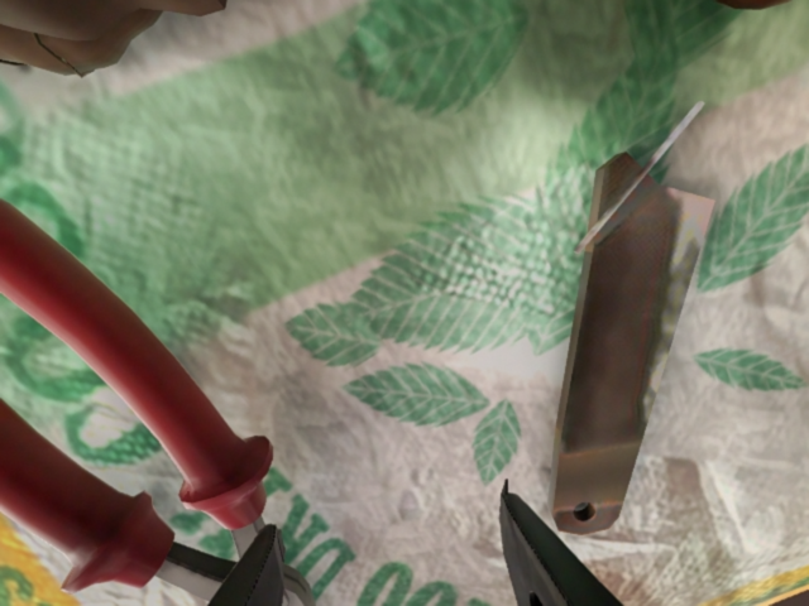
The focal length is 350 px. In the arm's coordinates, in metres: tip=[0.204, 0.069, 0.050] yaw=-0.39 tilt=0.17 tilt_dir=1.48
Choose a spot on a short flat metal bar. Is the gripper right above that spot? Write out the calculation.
Short flat metal bar: pixel (622, 270)
Spot straight below the gripper: (394, 427)
Gap right in the image ≈ 0.078 m
Gap up in the image ≈ 0.058 m
Image right, in the arm's axes = (cos(yaw), sin(yaw)) = (cos(-0.39), sin(-0.39)) = (0.925, -0.380)
Image up, in the arm's axes = (-sin(yaw), cos(yaw)) = (0.380, 0.925)
Move = gap right × image right + gap up × image up = 0.078 × (0.925, -0.380) + 0.058 × (0.380, 0.925) = (0.094, 0.024) m
Goal = tip + move = (0.204, 0.069) + (0.094, 0.024) = (0.298, 0.093) m
Distance to move = √(0.094² + 0.024²) = 0.097 m
Lined up (within 0.02 m)? 0.097 ≥ 0.02, so no
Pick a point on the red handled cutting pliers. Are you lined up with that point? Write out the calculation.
Red handled cutting pliers: pixel (209, 475)
Spot straight below the gripper: (394, 427)
Gap right in the image ≈ -0.055 m
Gap up in the image ≈ 0.004 m
Image right, in the arm's axes = (cos(yaw), sin(yaw)) = (cos(-0.39), sin(-0.39)) = (0.925, -0.380)
Image up, in the arm's axes = (-sin(yaw), cos(yaw)) = (0.380, 0.925)
Move = gap right × image right + gap up × image up = -0.055 × (0.925, -0.380) + 0.004 × (0.380, 0.925) = (-0.049, 0.025) m
Goal = tip + move = (0.204, 0.069) + (-0.049, 0.025) = (0.155, 0.094) m
Distance to move = √((-0.049)² + 0.025²) = 0.055 m
Lined up (within 0.02 m)? 0.055 ≥ 0.02, so no
